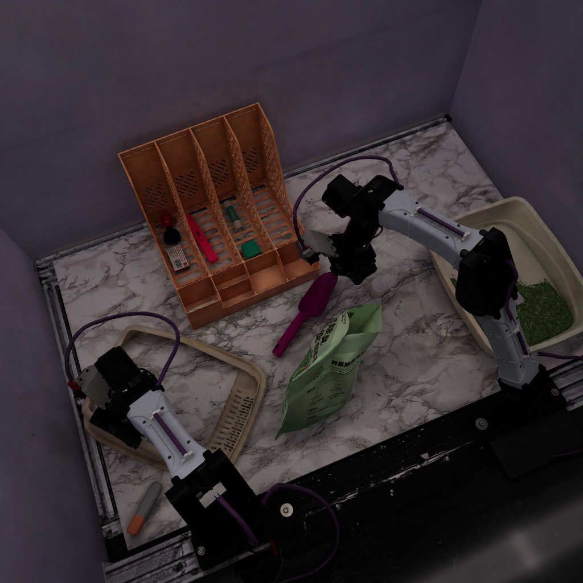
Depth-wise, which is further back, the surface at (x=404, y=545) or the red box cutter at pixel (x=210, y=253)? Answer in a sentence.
The red box cutter at pixel (x=210, y=253) is deeper.
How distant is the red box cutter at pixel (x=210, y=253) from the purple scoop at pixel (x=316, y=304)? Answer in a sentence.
That's roughly 0.29 m.
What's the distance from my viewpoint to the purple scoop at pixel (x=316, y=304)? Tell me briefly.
About 1.38 m from the camera.
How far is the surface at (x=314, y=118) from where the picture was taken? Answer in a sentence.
That's 1.46 m.
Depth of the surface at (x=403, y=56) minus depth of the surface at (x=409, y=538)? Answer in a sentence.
My estimate is 0.25 m.
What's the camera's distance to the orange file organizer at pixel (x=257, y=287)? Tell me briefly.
Maybe 1.39 m.
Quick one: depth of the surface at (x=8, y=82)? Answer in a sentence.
It's about 1.05 m away.
